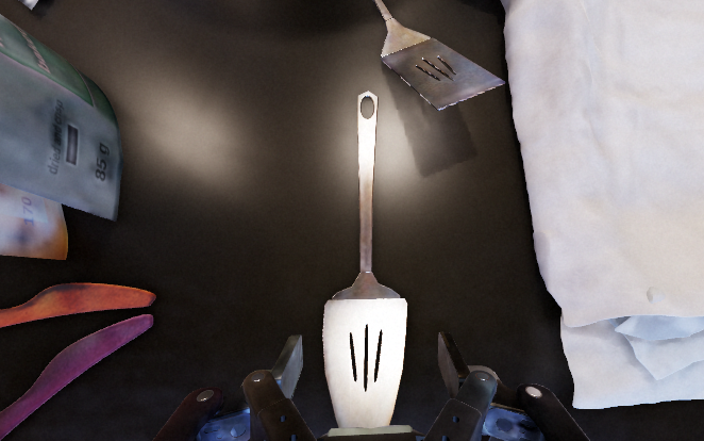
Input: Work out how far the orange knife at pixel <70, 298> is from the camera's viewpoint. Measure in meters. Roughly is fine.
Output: Looks like 0.21 m.
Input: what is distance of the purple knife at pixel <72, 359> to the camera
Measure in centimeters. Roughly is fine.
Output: Approximately 20 cm.
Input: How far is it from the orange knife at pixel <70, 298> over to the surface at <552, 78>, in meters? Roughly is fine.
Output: Estimated: 0.39 m.
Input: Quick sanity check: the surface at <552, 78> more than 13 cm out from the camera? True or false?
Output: true
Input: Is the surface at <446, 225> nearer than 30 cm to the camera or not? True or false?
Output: true
